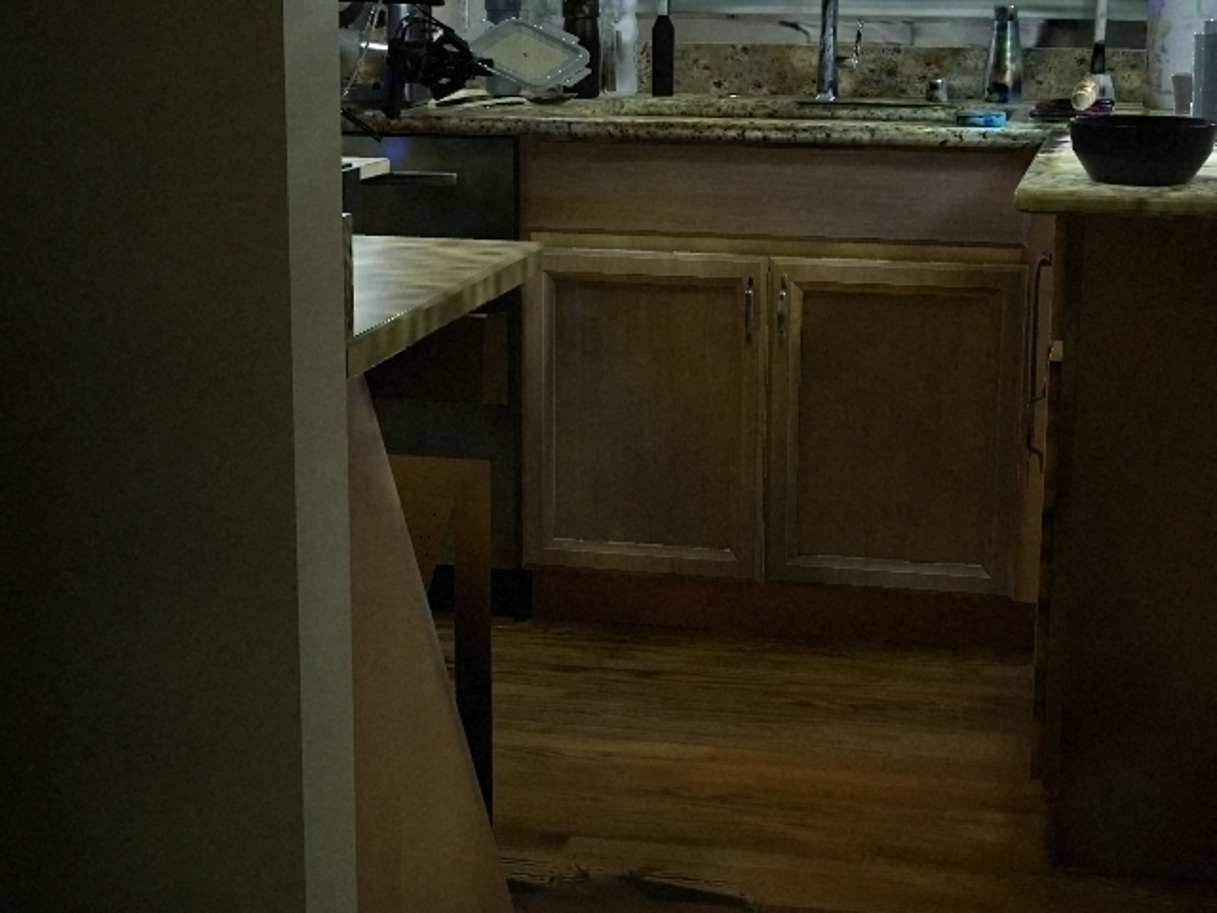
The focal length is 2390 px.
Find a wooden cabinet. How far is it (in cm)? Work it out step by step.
Location: (1058, 322)
Edges: (1050, 340), (1055, 218)
Apparent size = √((1055 - 1050)² + (340 - 218)²) = 122 px
Physical size ≈ 15.7 cm
Depth = focal length · physical size / apparent size = 2390 · 15.7 / 122 = 307.6 cm
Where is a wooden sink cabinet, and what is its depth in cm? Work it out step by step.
Location: (873, 499)
Edges: (884, 591), (898, 260)
Apparent size = √((898 - 884)² + (591 - 260)²) = 331 px
Physical size ≈ 56.8 cm
Depth = focal length · physical size / apparent size = 2390 · 56.8 / 331 = 410.1 cm
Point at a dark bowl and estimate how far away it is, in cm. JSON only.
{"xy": [1168, 155], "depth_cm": 299.9}
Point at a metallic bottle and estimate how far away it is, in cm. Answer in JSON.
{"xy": [1006, 92], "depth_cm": 436.4}
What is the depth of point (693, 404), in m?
4.09
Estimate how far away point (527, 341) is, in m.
4.13
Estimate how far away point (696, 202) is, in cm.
401.0
